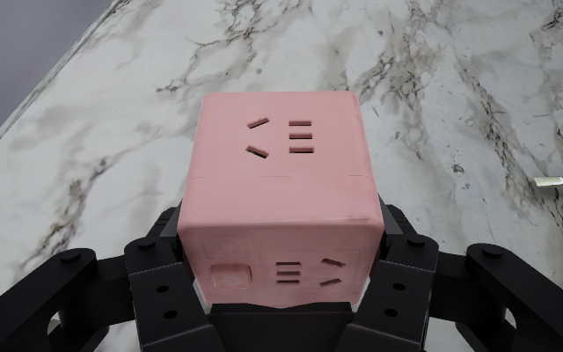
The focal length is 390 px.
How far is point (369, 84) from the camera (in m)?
0.286
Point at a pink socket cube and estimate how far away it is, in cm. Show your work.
Position in the image: (254, 213)
Opposite edges: (182, 200), (379, 198)
Span in the image = √((379 - 182)² + (200 - 198)²) = 197 px
Physical span ≈ 5.7 cm
Distance = focal length · physical span / span in the image = 390 · 5.7 / 197 = 11.3 cm
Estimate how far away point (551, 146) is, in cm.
26.1
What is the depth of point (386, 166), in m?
0.250
